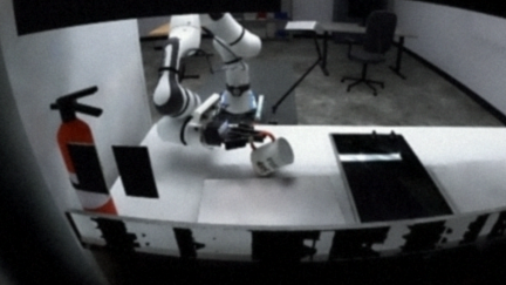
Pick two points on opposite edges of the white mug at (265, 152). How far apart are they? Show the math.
Real size ≈ 11.7 cm
Edges: (250, 158), (288, 143)
Size in pixels = sqrt((288 - 250)^2 + (158 - 143)^2) = 41 px
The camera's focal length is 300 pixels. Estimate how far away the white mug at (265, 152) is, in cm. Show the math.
Distance from the camera = focal length * real size / size in pixels = 300 * 11.7 / 41 = 85.6 cm
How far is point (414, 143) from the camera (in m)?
1.030
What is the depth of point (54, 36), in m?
0.619
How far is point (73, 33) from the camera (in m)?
0.701
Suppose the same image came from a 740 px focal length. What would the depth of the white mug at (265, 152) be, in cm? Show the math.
Distance from the camera = focal length * real size / size in pixels = 740 * 11.7 / 41 = 211.2 cm
